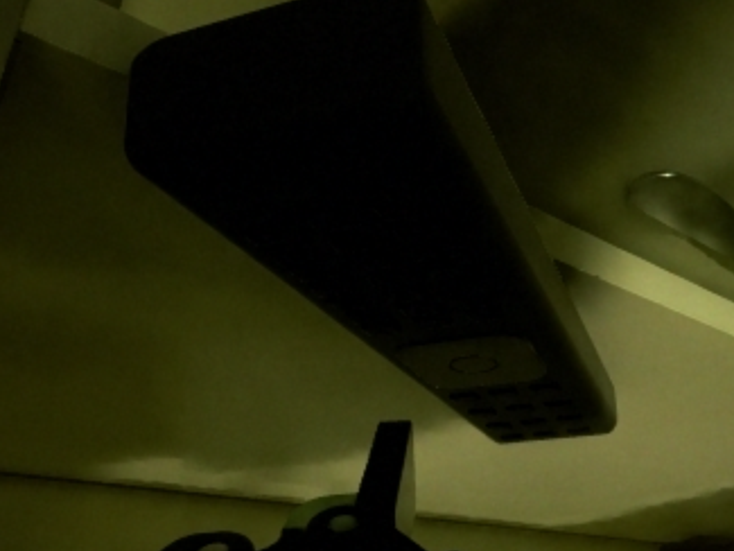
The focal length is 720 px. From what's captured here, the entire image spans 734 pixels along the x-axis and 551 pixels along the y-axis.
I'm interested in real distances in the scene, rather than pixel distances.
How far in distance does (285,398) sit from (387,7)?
216mm

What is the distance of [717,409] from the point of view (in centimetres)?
28.8

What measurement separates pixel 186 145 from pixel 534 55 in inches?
2.65

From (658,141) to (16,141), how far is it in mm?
132

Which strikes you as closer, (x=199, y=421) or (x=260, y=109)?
(x=260, y=109)

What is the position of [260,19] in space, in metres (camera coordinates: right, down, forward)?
(-0.015, -0.038, 0.114)

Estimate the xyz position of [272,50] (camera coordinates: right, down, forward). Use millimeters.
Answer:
(-13, -33, 111)

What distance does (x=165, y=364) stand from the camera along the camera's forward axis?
10.55 inches

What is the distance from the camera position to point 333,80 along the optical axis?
105mm

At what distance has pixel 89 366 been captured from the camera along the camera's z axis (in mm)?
274

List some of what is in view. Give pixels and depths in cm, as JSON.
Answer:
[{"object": "utensil", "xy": [658, 188], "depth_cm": 16.8}]

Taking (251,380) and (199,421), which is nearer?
(251,380)

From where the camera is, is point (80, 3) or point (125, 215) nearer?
point (80, 3)

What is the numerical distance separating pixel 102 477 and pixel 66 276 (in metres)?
0.291

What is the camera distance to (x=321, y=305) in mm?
159

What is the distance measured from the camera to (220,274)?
0.200 m

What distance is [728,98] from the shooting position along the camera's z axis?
14.2cm

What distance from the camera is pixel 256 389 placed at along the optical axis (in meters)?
0.290
